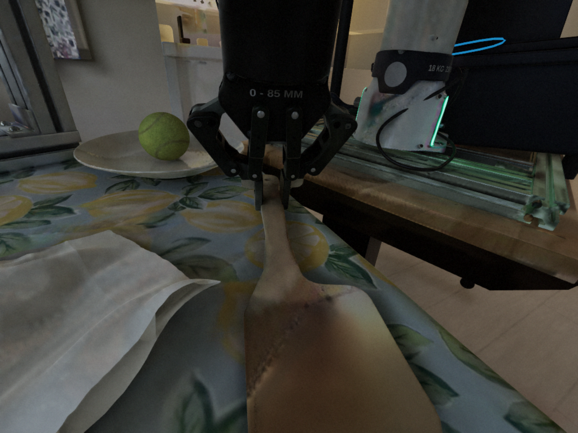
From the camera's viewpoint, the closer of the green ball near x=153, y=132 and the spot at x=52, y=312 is the spot at x=52, y=312.
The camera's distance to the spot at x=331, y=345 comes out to 137 mm.
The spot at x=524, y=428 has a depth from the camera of 124 mm.
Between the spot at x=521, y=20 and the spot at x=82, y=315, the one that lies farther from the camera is the spot at x=521, y=20.
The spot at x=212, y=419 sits 118 mm from the camera.
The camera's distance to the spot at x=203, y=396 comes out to 126 mm.
